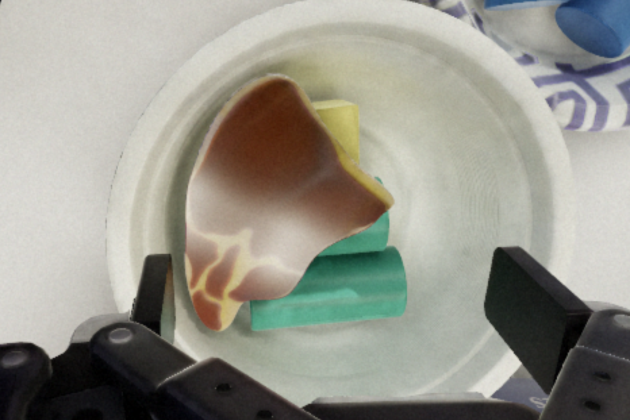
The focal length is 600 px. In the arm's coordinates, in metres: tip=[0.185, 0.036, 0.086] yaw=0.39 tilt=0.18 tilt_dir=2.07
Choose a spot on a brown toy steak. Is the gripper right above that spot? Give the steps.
Brown toy steak: at (285, 172)
Going straight down, the gripper lands at: (308, 231)
Offset right in the picture ~ -0.009 m
Offset up in the picture ~ 0.021 m
Picture right, in the arm's axes = (cos(yaw), sin(yaw)) = (cos(0.39), sin(0.39)) = (0.925, 0.380)
Picture up, in the arm's axes = (-sin(yaw), cos(yaw)) = (-0.380, 0.925)
Move = offset right * picture right + offset up * picture up = -0.009 * (0.925, 0.380) + 0.021 * (-0.380, 0.925) = (-0.016, 0.016) m
New position = tip + move = (0.185, 0.036) + (-0.016, 0.016) = (0.169, 0.052) m
Length of the move = sqrt((-0.016)**2 + 0.016**2) = 0.023 m
Lined up (within 0.02 m)? 0.023 >= 0.02, so no
